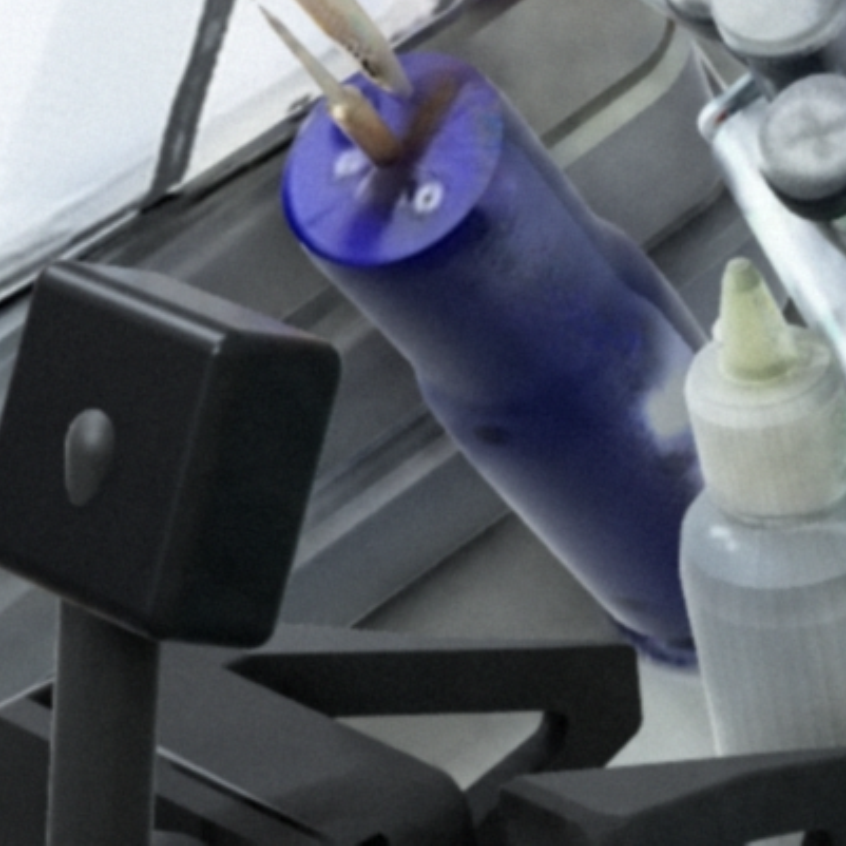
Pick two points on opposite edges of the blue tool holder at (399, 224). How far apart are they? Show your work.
True span ≈ 3.5 cm
Opposite edges: (398, 348), (580, 196)
Apparent span = √((580 − 398)² + (348 − 196)²) = 237 px
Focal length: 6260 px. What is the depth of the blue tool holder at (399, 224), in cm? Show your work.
Distance = focal length × true span ÷ apparent span = 6260 × 3.5 ÷ 237 = 92.4 cm
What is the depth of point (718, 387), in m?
0.890
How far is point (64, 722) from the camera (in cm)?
82.1
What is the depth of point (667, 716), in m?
0.979
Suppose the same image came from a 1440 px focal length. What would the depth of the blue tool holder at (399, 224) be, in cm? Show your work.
Distance = focal length × true span ÷ apparent span = 1440 × 3.5 ÷ 237 = 21.3 cm
